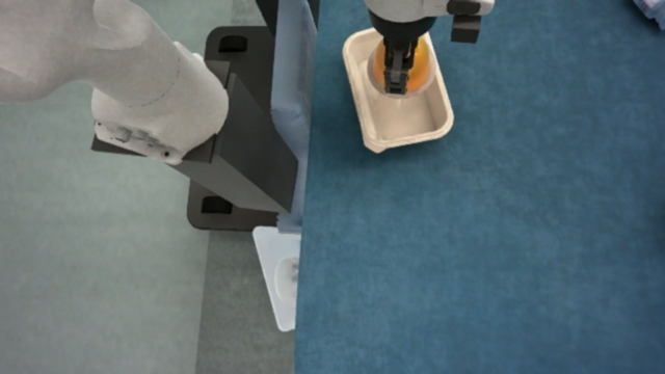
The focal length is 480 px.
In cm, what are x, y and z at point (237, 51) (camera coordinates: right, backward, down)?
(-30.6, -154.6, -43.7)

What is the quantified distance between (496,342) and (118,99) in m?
0.577

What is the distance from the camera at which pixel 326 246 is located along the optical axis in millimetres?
690

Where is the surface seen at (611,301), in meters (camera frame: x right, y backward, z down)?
(0.362, -0.622, 0.149)

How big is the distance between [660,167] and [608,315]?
214mm

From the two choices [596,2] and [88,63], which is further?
[596,2]

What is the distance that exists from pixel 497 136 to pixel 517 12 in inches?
7.98

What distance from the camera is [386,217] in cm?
68.8

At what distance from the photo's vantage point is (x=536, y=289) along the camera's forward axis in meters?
0.638

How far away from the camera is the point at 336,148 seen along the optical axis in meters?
0.723

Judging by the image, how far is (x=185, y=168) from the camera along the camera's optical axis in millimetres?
884

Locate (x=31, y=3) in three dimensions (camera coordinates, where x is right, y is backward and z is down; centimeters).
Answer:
(-25.3, -40.4, -15.4)

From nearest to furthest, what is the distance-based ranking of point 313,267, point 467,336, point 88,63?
point 88,63, point 467,336, point 313,267

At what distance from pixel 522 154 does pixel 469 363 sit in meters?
0.297

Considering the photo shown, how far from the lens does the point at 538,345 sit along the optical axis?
622 mm

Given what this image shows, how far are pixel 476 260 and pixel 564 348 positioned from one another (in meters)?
0.153

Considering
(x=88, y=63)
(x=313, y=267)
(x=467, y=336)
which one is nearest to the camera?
(x=88, y=63)

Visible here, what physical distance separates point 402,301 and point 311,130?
0.287 m

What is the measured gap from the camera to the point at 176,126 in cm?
68.7

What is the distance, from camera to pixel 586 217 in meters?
0.651

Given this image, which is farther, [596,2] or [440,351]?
[596,2]

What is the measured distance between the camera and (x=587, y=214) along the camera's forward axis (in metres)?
0.652
